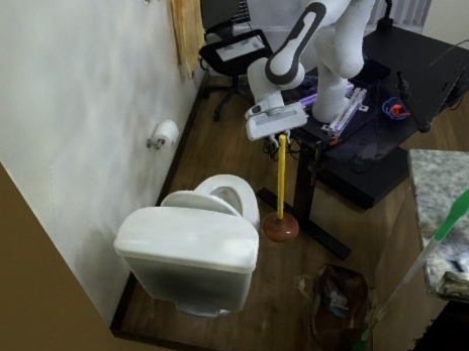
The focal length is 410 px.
Prompt: Work out how far the white toilet paper roll is from the camera's viewpoint.
(A) 7.2 ft
(B) 13.2 ft
Response: A

Prompt: What is the longest dimension of the toilet tank lid near (217, 239)?
(A) 0.8 ft
(B) 1.6 ft
Response: B

Prompt: What's the depth to the white toilet seat?
(A) 3.8 ft
(B) 6.3 ft
(C) 10.5 ft
Response: B

Prompt: Distance of the plunger from the lens?
(A) 19.1 ft
(B) 35.6 ft
(C) 5.5 ft
(D) 10.2 ft
Response: C

